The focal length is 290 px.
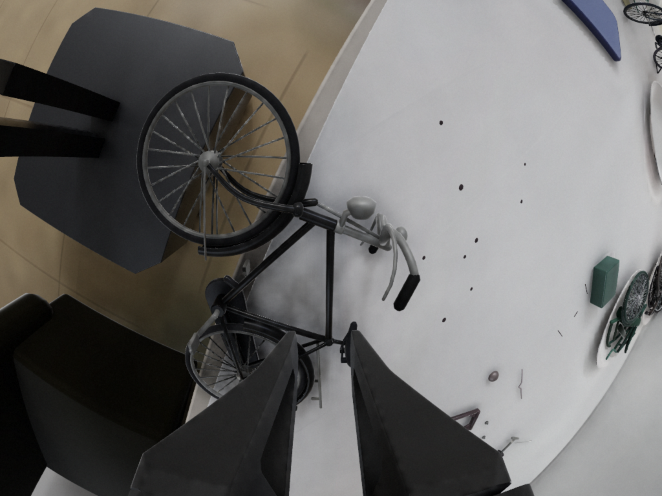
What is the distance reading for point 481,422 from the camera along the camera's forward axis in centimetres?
20.9

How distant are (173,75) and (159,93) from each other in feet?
0.17

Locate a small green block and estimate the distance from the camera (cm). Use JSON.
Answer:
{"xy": [603, 286], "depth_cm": 17.9}

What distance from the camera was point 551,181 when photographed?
158 mm

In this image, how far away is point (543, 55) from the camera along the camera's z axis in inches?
5.28

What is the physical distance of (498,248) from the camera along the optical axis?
16.2 centimetres

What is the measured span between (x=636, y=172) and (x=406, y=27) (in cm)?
30.8

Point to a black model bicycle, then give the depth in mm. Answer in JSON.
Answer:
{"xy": [228, 301], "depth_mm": 121}

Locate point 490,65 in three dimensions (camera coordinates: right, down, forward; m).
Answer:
(0.097, -0.112, 0.132)

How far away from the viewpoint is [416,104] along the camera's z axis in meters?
0.13

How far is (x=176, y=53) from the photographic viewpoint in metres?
0.49

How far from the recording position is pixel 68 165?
1.627ft

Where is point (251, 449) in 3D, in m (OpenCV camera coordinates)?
(-0.015, 0.039, 0.044)

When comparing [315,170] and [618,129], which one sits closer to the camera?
[315,170]

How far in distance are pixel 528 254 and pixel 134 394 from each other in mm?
937

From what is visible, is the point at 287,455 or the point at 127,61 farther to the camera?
the point at 127,61

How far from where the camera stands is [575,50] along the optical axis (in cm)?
13.6

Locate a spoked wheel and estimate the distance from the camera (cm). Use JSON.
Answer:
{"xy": [624, 311], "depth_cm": 20.0}

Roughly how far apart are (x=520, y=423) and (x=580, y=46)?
38.5 centimetres

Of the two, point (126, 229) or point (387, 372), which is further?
point (126, 229)
